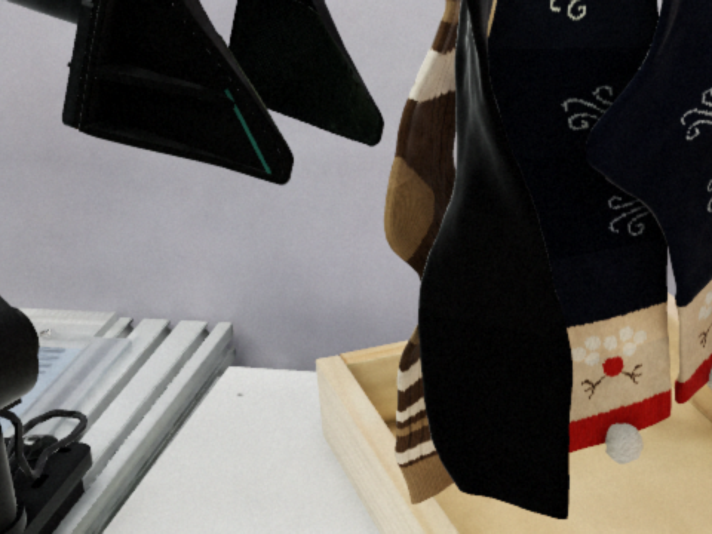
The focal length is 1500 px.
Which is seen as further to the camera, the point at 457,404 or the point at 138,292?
the point at 138,292

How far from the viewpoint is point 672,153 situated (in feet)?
2.041

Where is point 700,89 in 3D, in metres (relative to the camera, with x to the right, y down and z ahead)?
(0.143, -0.074, 0.620)

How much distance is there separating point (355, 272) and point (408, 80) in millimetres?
149

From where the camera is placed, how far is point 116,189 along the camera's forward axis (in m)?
1.090

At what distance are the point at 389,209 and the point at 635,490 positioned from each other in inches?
13.12

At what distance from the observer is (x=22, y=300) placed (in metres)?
1.151

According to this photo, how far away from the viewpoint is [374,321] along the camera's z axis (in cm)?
107.9

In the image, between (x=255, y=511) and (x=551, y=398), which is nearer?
(x=551, y=398)

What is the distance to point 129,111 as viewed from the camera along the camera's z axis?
0.579 m

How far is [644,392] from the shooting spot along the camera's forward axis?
677mm

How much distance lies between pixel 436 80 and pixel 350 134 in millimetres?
48

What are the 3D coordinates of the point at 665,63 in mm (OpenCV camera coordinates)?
(124, -82, 598)

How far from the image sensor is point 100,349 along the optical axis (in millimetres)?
1074

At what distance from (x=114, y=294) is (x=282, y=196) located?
0.162 m

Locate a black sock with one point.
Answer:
(472, 365)

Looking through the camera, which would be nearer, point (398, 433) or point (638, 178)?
point (638, 178)

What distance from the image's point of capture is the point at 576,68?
621 millimetres

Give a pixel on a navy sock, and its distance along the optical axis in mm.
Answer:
(702,74), 617 mm
